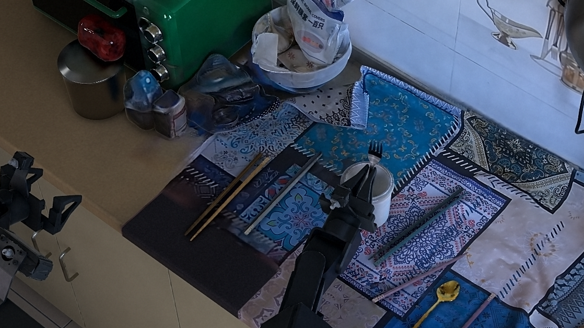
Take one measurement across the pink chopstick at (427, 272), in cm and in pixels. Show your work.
Physical size ≈ 20.3 cm
Opposite edges: (371, 301), (467, 253)
Size in pixels = √((467 − 371)² + (301 − 253)²) = 107 px
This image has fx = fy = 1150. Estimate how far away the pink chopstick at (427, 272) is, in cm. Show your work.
Distance = focal length × physical size ÷ size in pixels = 1150 × 20.3 ÷ 107 = 218.2 cm
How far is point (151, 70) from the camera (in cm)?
227.4
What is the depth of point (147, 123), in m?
2.27
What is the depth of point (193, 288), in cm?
221.1
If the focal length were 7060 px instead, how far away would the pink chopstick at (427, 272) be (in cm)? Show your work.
Distance = focal length × physical size ÷ size in pixels = 7060 × 20.3 ÷ 107 = 1339.4 cm
